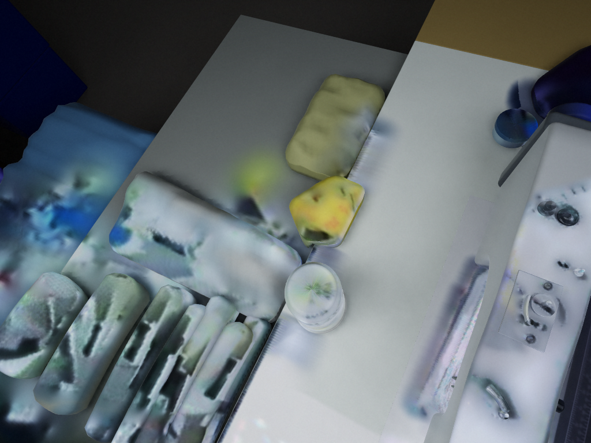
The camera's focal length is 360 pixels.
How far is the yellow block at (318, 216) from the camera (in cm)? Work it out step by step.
Physical size ~ 15.6 cm
Edge pixels: (305, 245), (339, 175)
Apparent size = sqrt((339 - 305)**2 + (245 - 175)**2) = 78 px
Depth = focal length * physical size / apparent size = 360 * 15.6 / 78 = 72.0 cm
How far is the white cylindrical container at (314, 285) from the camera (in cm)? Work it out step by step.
Physical size ~ 8.6 cm
Edge pixels: (289, 311), (341, 285)
Apparent size = sqrt((341 - 289)**2 + (311 - 285)**2) = 58 px
Depth = focal length * physical size / apparent size = 360 * 8.6 / 58 = 53.4 cm
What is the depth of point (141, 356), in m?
0.639
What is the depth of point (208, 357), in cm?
64.7
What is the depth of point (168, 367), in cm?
62.2
